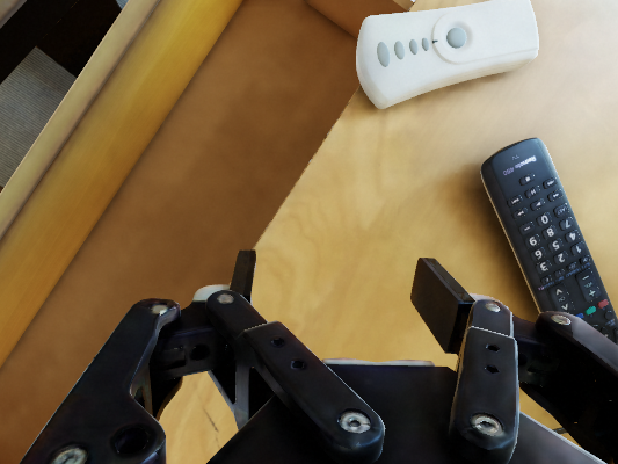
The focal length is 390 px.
What's the z-distance of the black remote control near x=555, y=266 from the camera? No need to be exact.
about 12 in
What's the z-distance of the white remote control near x=478, y=41 from the camera? No need to be exact.
about 11 in
What's the z-distance of the point at x=254, y=36 from the camera? No need to be exact.
about 20 in
What's the z-distance of the point at x=157, y=316 from the camera? No need to be exact.
about 4 in
What's the z-distance of the point at x=148, y=6 from the camera? No need to be exact.
about 13 in
What's the z-distance of the point at x=63, y=289 from the camera? No need to be exact.
about 19 in
How far into the scene is the point at x=501, y=37, counting from the camera? No need to be exact.
about 11 in
Depth to the point at x=210, y=92, please. No need to be exact.
about 20 in
